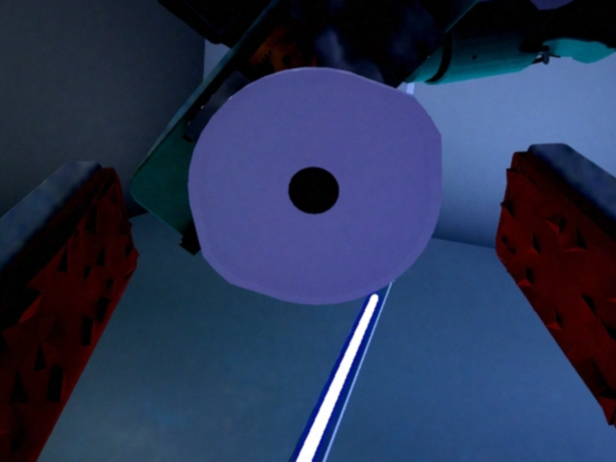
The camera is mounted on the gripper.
Which is closest to the camera between pixel (x=414, y=106) and pixel (x=352, y=376)?
Answer:
pixel (x=414, y=106)
What's the distance from my viewpoint to pixel (x=305, y=38) in cm? Leave out the unit.
Answer:
15.0
I need the depth offset of pixel (x=234, y=6) relative to pixel (x=526, y=223), please. (in cm) Leave out the unit.
Answer:
6.9
What's the depth of pixel (x=108, y=250) in this frame in cm? Leave out the unit.
Answer:
6.5
Guess how far pixel (x=245, y=285) is from the lens. (in cm) Leave out the unit.
Answer:
8.7
Distance, pixel (x=305, y=38) to pixel (x=352, y=376) in cm? Leave out the unit.
Answer:
113.1
